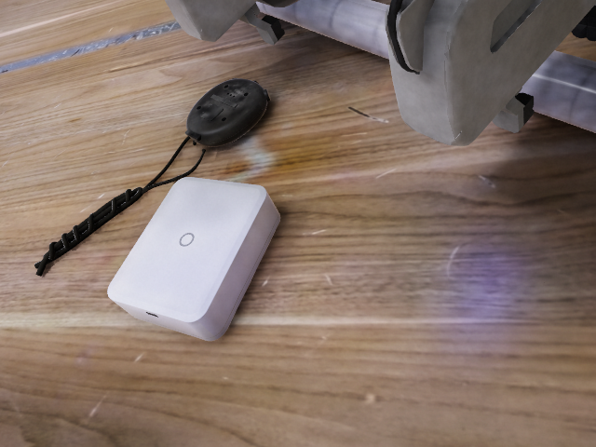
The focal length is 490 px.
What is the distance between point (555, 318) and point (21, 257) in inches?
14.90

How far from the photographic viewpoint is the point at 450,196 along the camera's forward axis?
0.975 ft

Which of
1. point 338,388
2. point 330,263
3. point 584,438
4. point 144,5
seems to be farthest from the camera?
point 144,5

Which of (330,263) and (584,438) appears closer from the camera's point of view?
(584,438)

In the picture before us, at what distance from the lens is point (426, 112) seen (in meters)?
0.22

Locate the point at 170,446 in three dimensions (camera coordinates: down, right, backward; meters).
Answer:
(0.118, -0.067, -0.260)

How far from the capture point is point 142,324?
31.4 centimetres

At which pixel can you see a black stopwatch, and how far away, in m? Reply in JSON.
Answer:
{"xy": [237, 101], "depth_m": 0.391}

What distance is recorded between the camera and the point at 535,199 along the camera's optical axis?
0.28 metres

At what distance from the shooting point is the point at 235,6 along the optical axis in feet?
1.25

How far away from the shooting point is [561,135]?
0.975 feet

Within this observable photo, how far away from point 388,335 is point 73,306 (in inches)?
8.71

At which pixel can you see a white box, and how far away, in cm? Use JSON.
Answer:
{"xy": [191, 268], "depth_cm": 29.1}

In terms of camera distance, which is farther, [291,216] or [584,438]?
[291,216]

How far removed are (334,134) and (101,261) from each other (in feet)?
0.64

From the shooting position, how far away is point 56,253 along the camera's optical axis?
0.38 meters

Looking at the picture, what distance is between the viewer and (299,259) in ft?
1.00

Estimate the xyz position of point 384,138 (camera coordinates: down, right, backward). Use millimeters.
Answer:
(-59, 60, -343)
